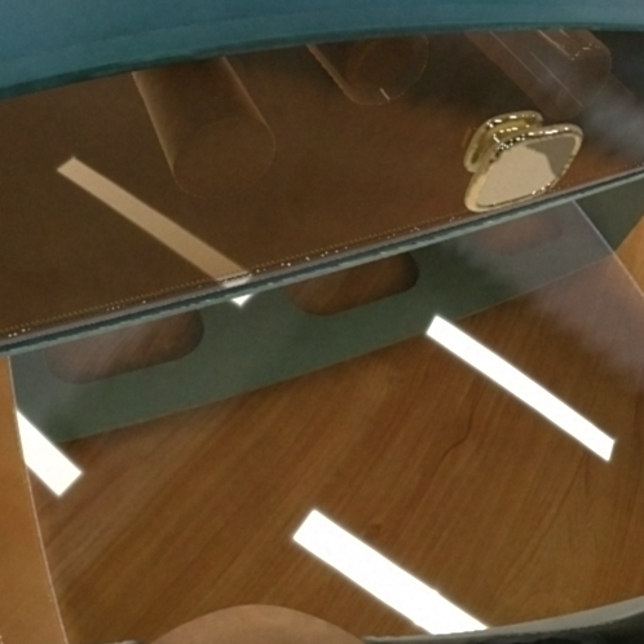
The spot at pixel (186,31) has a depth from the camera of 0.081 metres.
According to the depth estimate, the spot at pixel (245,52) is 0.084 metres from the camera.
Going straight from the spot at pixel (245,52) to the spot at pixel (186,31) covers 0.011 metres.
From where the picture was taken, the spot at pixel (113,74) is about 0.076 metres away.
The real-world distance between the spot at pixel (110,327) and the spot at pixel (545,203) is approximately 0.156 metres.
